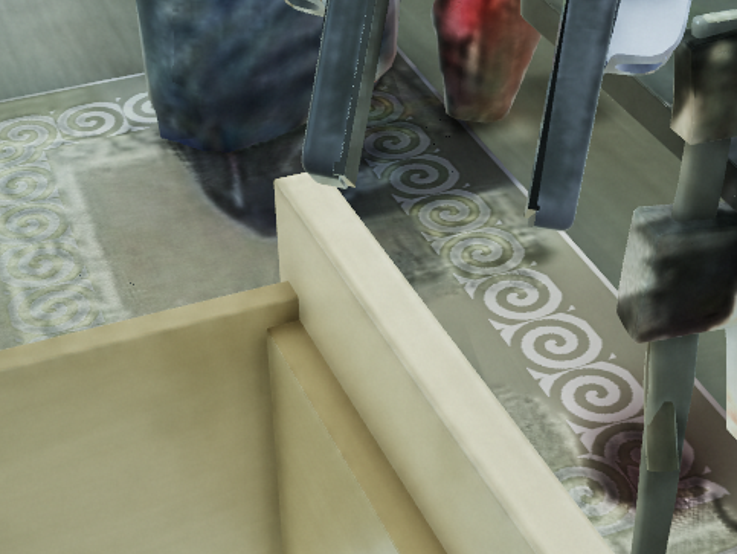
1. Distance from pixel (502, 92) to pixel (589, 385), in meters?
Approx. 0.57 m
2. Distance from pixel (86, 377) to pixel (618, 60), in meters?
Approx. 0.31 m
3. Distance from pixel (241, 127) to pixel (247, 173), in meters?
Approx. 0.07 m
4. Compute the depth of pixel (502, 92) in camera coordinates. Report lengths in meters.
Approx. 1.95 m
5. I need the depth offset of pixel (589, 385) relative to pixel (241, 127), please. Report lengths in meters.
Approx. -0.42 m
